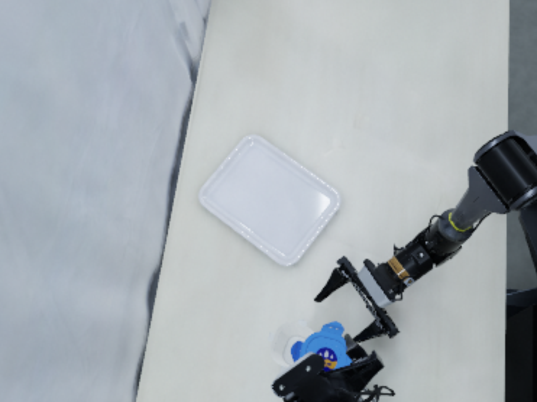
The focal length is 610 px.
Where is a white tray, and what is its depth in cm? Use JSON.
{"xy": [252, 197], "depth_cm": 127.3}
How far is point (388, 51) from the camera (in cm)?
135.9
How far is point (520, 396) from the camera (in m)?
1.43
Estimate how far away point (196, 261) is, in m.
1.24
